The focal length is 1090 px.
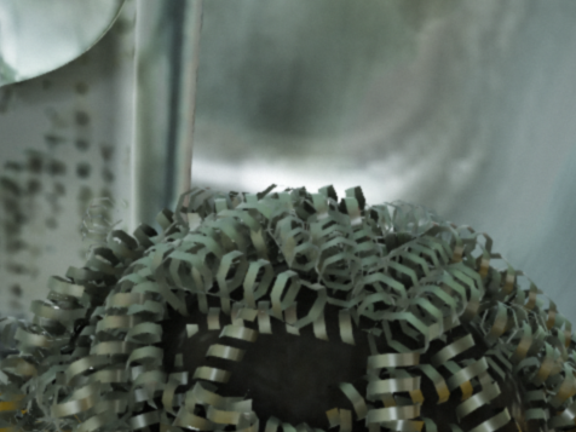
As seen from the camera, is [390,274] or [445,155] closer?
[390,274]

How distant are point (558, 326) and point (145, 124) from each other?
12.9 centimetres

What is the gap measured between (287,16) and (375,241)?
285mm

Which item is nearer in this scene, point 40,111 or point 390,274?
point 390,274

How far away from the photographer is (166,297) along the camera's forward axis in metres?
0.082

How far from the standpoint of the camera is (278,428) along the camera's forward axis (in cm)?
7.9

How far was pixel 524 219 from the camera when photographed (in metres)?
0.342

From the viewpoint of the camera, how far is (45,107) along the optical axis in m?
0.272

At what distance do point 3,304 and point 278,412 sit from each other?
235 millimetres

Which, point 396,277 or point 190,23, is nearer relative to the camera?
point 396,277

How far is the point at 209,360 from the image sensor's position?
0.081 m

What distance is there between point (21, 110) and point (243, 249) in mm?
203

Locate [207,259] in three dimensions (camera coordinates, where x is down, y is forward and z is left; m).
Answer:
(0.003, 0.084, 0.006)

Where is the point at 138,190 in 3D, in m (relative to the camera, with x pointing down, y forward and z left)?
(-0.005, 0.218, 0.030)

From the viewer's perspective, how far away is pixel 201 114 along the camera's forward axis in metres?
0.381

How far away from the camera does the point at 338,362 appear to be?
8.0 centimetres

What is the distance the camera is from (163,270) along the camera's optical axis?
3.25 inches
